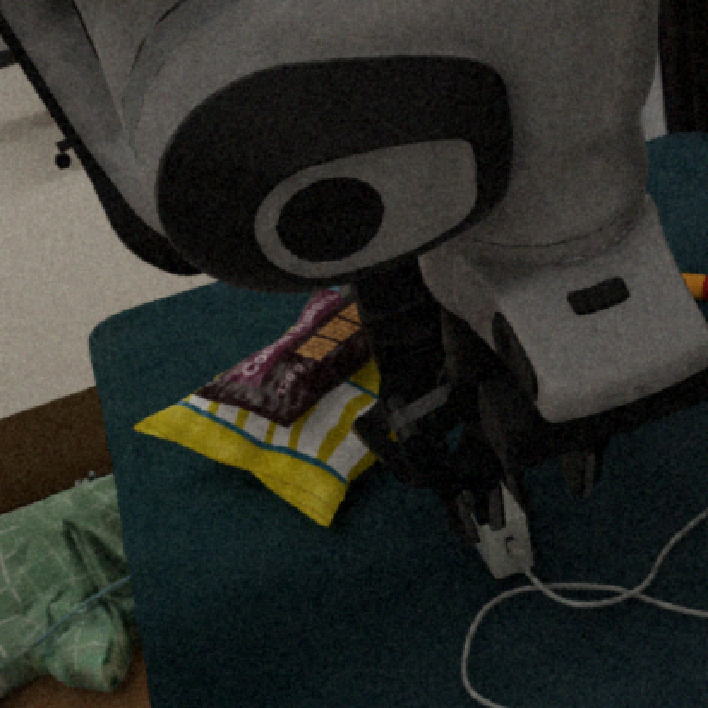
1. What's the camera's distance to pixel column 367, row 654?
approximately 27.3 inches
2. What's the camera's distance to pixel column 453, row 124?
approximately 12.9 inches
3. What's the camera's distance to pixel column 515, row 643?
approximately 26.5 inches
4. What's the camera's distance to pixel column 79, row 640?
approximately 40.0 inches
